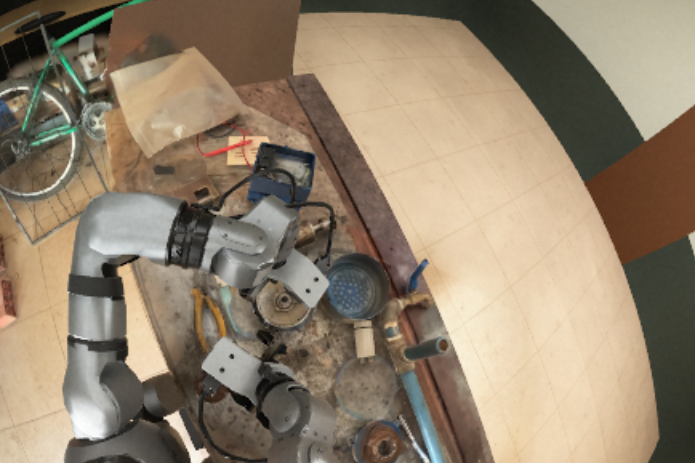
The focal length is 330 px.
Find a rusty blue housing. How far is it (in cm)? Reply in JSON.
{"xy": [385, 442], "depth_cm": 51.3}
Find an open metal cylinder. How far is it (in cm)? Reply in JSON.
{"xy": [367, 290], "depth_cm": 62.4}
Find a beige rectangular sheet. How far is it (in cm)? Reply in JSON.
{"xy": [162, 101], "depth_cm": 60.0}
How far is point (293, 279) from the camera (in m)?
0.41
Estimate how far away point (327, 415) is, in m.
0.30
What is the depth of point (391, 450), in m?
0.49
